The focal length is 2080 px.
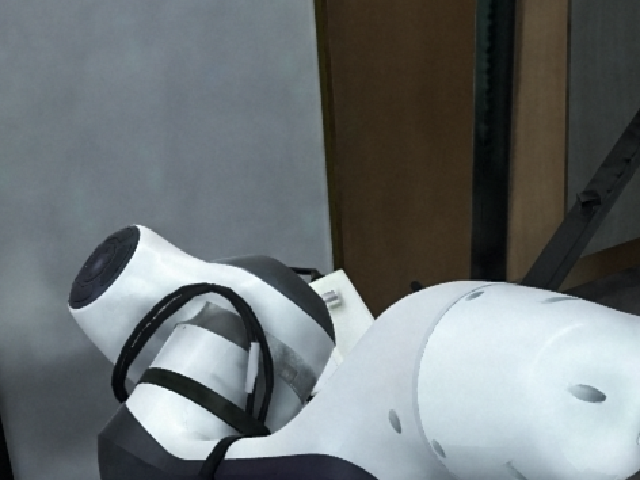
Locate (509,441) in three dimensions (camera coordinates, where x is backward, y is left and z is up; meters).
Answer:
(-1.040, -0.095, -0.101)

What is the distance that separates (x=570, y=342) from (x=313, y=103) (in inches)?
63.37

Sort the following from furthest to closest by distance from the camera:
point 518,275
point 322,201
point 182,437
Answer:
point 518,275, point 322,201, point 182,437

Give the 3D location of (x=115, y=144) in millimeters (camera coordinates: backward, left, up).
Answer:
(-2521, 247, 116)

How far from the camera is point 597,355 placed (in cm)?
102.3

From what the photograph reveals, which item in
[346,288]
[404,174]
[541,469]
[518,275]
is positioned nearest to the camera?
[541,469]

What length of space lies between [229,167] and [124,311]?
4.213ft

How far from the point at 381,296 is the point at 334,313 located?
1.59 meters

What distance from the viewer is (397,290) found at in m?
3.07

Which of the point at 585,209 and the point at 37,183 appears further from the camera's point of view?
the point at 37,183

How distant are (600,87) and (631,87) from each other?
5.6 cm

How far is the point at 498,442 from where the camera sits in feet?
3.43

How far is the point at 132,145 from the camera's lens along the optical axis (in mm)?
2533

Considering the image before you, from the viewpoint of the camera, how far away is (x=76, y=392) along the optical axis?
2.73 metres

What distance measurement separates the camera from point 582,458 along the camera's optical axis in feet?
3.36

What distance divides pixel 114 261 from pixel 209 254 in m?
1.34

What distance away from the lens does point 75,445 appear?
2781 millimetres

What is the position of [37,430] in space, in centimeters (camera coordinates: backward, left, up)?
(-273.7, 37.1, -25.0)

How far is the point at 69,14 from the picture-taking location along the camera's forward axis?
2386 millimetres

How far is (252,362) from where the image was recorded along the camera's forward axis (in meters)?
1.28

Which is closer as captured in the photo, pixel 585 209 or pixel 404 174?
pixel 585 209

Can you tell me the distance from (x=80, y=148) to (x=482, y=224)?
3.644ft
